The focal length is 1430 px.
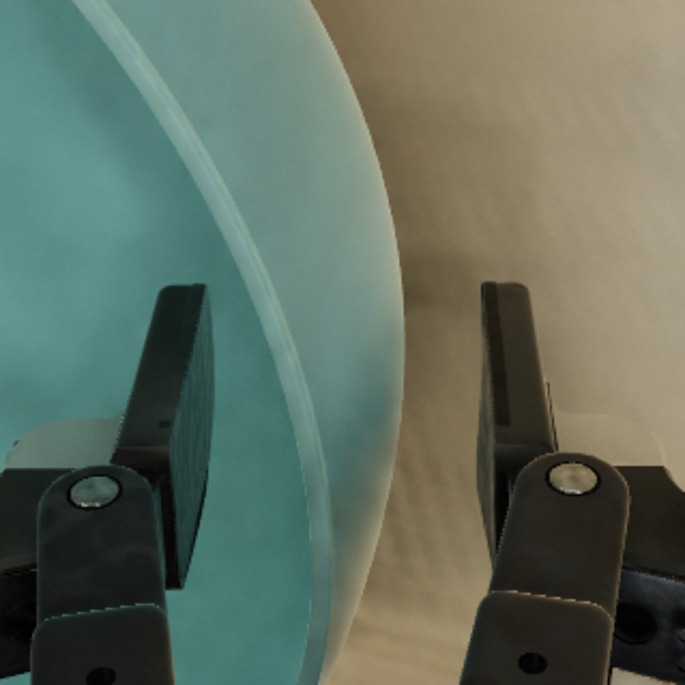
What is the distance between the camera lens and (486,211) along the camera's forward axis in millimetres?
203

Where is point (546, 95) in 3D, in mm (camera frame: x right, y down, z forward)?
(27, -33, 190)

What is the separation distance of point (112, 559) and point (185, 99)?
1.78 inches

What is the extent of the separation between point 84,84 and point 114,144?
1.0 centimetres

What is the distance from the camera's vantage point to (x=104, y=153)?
22.1 cm

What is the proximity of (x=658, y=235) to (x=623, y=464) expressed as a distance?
48 mm

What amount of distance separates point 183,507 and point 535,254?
2.59 inches

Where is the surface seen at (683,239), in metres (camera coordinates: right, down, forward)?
(0.046, -0.014, 0.192)

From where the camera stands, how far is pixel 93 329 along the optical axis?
243mm

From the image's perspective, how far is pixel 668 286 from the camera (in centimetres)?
19.7

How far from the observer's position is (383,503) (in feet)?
0.558

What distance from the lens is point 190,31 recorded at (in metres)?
0.135

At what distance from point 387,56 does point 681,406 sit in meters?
0.066

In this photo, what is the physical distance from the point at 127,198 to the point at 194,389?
0.189 ft

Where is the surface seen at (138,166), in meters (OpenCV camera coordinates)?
(-0.031, -0.027, 0.220)

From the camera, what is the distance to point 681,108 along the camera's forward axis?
0.182 metres

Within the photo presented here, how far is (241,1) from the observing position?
0.145 m

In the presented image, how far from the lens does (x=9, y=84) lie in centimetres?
22.3
